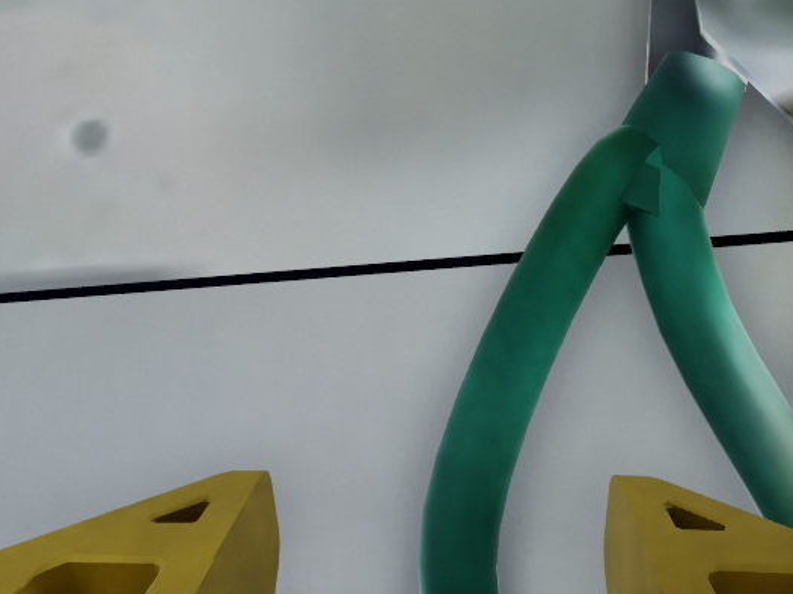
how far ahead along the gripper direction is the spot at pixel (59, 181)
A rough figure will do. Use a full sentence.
In the gripper's forward direction, the gap from the tips to the spot at pixel (59, 181) measures 5 cm.
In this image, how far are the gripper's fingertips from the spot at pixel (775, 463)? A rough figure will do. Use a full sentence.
The straight-line distance between the gripper tips and the spot at pixel (775, 463) is 5 cm.
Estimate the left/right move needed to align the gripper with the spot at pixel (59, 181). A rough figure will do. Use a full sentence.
In the left-right direction, the spot at pixel (59, 181) is displaced from the claw by 7 cm left.
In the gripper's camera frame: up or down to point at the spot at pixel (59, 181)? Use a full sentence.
To point right at the spot at pixel (59, 181), the image-frame shift for the gripper is up.
